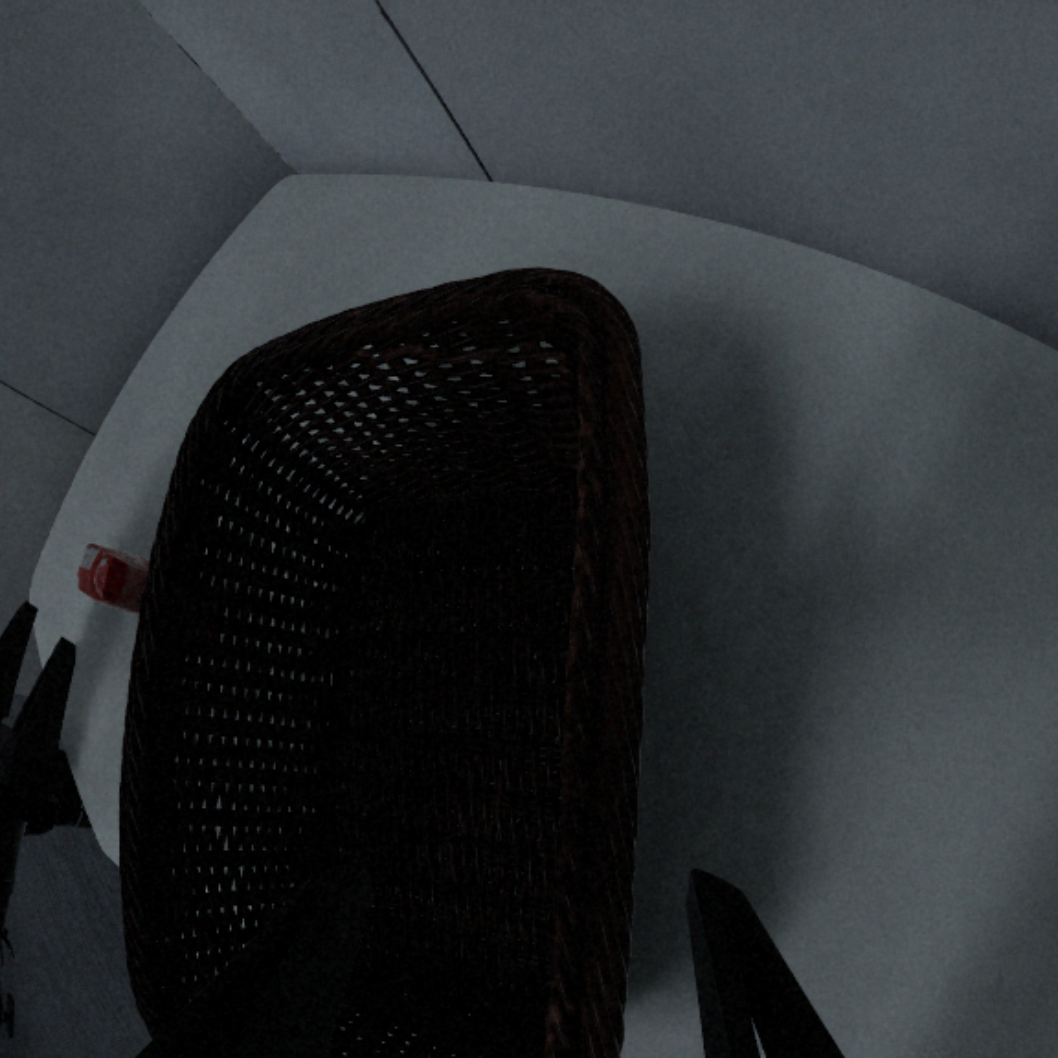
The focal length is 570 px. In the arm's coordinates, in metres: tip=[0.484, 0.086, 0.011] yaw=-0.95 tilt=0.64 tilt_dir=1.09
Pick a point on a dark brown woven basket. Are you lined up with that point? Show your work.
Dark brown woven basket: at (572, 454)
Where the gripper would land if lowered vertically: (571, 875)
Offset right in the image ≈ -0.025 m
Offset up in the image ≈ 0.127 m
Image right, in the arm's axes = (cos(yaw), sin(yaw)) = (cos(-0.95), sin(-0.95)) = (0.582, -0.813)
Image up, in the arm's axes = (-sin(yaw), cos(yaw)) = (0.813, 0.582)
Move = offset right · image right + offset up · image up = -0.025 · (0.582, -0.813) + 0.127 · (0.813, 0.582) = (0.089, 0.094) m
New position = tip + move = (0.484, 0.086) + (0.089, 0.094) = (0.573, 0.180) m
Distance to move = √(0.089² + 0.094²) = 0.129 m
Lined up (within 0.02 m)? 0.129 ≥ 0.02, so no
